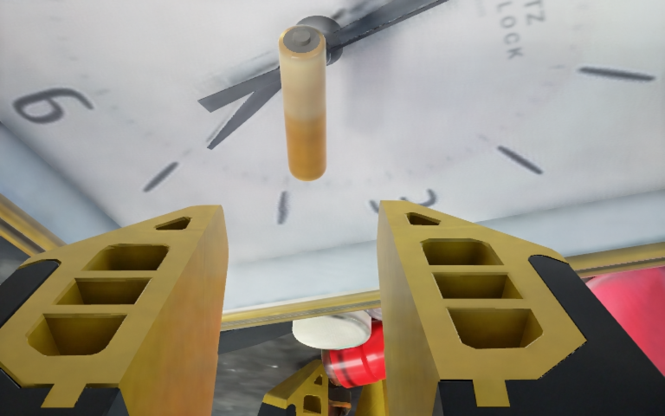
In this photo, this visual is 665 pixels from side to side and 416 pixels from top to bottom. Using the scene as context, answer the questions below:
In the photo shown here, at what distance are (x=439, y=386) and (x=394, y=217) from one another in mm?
50

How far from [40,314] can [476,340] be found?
0.058m

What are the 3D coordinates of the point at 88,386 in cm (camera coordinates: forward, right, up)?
(7.9, -2.7, -2.0)

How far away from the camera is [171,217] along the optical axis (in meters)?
0.128

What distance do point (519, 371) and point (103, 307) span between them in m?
0.054

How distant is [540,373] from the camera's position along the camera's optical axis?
80 mm

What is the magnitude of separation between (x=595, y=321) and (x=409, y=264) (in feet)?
0.091

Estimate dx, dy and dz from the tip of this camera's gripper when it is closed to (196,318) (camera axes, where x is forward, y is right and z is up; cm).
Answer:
(-2.4, -1.7, -1.4)

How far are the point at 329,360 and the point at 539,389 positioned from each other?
0.305 meters

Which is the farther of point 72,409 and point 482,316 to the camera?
point 482,316

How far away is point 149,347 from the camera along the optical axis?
91mm

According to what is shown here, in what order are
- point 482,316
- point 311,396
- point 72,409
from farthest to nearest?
point 311,396 > point 482,316 > point 72,409

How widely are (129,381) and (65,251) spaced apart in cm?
3.8

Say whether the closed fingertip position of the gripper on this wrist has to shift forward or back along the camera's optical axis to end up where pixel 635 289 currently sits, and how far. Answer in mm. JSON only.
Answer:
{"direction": "forward", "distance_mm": 181}

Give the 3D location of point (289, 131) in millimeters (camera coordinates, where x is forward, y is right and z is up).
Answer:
(175, -10, 19)

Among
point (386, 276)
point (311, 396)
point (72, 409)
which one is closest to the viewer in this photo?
point (72, 409)

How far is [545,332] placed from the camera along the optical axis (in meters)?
0.089

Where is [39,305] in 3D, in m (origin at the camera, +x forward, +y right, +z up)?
(0.097, -0.039, -0.013)

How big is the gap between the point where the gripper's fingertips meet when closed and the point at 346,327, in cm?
21.7

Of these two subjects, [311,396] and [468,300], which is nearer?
[468,300]

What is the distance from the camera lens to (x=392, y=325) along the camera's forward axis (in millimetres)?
121

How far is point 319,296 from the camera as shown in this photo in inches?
10.80

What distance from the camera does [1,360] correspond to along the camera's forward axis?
84 millimetres

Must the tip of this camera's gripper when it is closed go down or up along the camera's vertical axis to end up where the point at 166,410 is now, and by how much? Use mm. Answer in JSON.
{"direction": "down", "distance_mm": 24}

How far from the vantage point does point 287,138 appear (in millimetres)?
180

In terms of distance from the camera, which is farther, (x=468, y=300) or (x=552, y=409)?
(x=468, y=300)

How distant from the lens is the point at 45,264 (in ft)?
0.358
